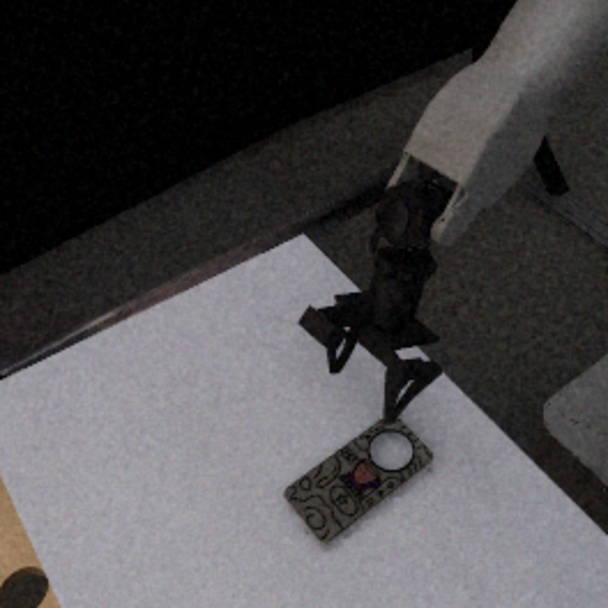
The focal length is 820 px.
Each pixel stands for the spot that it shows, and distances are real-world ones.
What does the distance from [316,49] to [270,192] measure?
42.4 centimetres

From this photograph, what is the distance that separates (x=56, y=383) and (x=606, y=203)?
5.091 feet

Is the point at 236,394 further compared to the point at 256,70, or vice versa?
the point at 256,70

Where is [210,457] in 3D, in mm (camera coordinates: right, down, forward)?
(-105, 169, 1006)

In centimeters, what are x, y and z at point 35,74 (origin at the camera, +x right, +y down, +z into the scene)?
(-57.4, -49.5, 174.9)

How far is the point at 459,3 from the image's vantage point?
239.5 cm

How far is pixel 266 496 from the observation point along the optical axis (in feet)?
3.181

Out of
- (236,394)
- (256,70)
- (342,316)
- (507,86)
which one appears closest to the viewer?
(507,86)

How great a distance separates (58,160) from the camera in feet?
6.278

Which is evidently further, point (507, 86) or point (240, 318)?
point (240, 318)

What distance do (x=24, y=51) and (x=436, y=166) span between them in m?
1.223

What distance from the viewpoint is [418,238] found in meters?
0.801

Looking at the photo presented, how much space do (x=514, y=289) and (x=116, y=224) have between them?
100.9cm

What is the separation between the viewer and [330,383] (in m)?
1.065

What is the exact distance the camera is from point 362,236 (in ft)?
6.782

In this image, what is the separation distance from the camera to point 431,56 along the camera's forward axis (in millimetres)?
2469

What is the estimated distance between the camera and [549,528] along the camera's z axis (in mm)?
926
